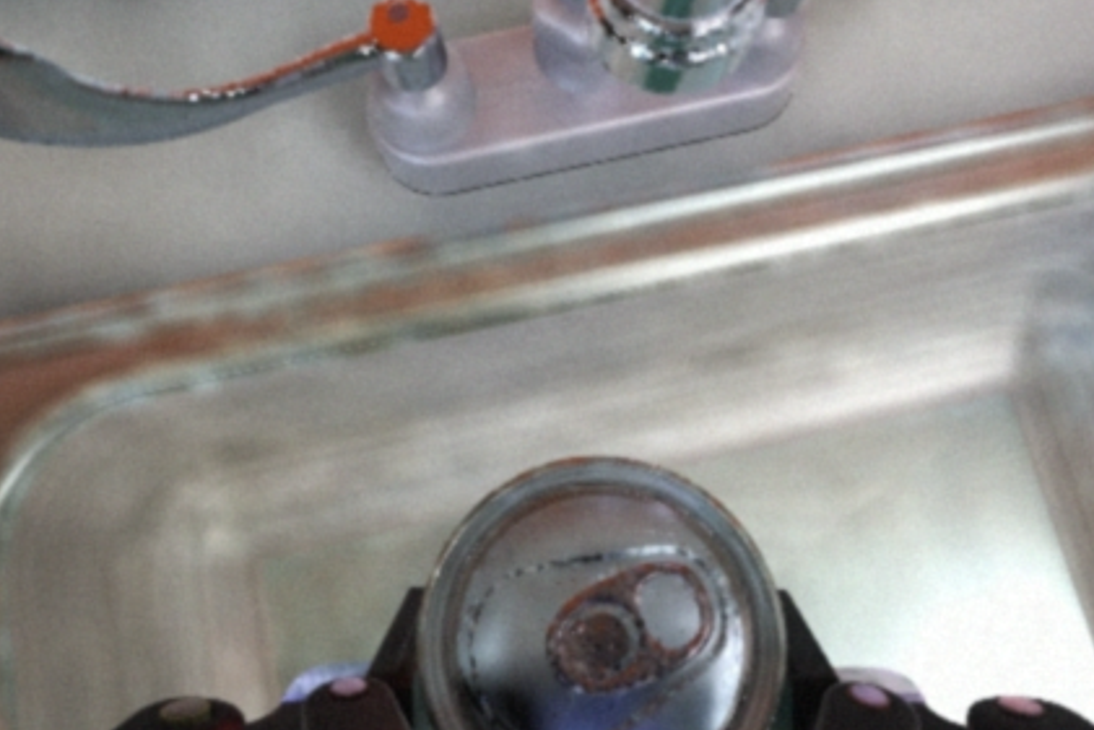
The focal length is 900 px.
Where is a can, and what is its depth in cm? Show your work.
Position in the image: (619, 585)
Opposite edges: (416, 640), (787, 640)
Size in pixels = 787 - 416 = 371 px
Actual size ≈ 5.4 cm
Distance from the camera = focal length * actual size / size in pixels = 900 * 5.4 / 371 = 13.1 cm
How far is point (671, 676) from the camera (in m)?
0.131
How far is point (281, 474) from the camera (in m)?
0.364
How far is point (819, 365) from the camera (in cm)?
38.0
